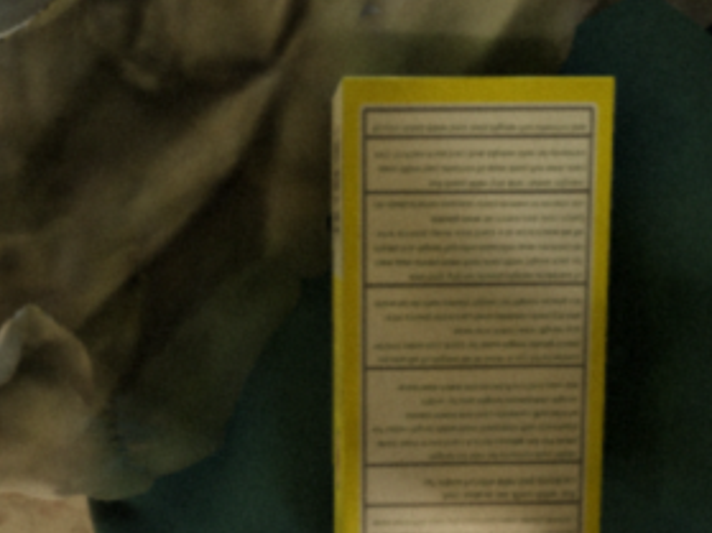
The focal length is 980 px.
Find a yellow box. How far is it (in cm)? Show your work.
Pixel: (463, 414)
Opposite edges: (334, 369), (604, 369)
Apparent span = 604 − 334 = 270 px
Actual span ≈ 4.6 cm
Distance from the camera = focal length × actual span ÷ apparent span = 980 × 4.6 ÷ 270 = 16.7 cm
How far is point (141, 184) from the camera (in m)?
0.198
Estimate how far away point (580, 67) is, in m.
0.180
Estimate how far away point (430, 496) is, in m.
0.170
